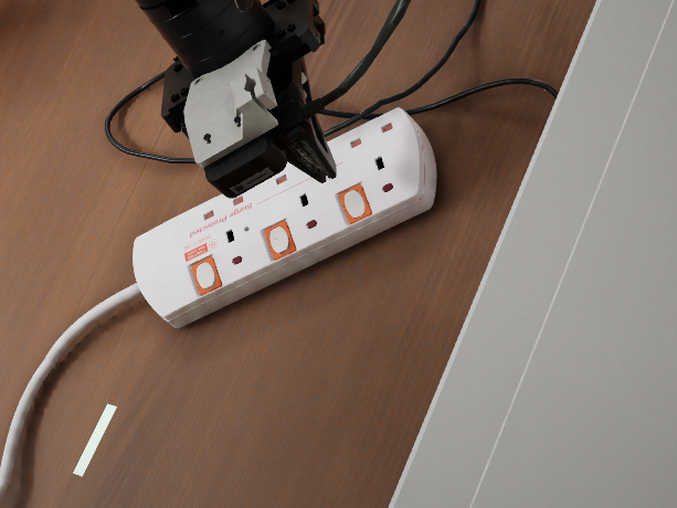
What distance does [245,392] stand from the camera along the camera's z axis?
1243 millimetres

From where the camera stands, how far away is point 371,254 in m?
1.243

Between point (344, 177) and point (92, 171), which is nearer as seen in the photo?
point (344, 177)

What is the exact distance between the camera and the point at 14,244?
137.8cm

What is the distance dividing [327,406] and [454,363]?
1.560 ft

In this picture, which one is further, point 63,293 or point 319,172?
point 63,293

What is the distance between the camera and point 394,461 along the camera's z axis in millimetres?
1176

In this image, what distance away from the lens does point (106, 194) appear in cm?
135.9

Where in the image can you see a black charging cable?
(366,115)

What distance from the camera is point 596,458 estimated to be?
2.289ft

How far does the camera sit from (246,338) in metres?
1.259

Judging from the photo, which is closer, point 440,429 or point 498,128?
point 440,429

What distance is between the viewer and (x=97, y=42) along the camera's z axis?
1.421m

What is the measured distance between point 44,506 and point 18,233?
8.20 inches

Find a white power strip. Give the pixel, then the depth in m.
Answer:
(325,223), 1.237 m

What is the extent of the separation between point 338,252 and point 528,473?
0.554m

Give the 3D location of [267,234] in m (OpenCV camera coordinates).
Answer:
(-0.045, -0.012, 1.251)

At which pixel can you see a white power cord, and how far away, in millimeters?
(25, 403), 1303 millimeters

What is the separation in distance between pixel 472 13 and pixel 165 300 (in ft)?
0.887

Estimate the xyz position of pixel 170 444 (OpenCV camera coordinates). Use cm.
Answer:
(-10.6, 12.0, 125.2)
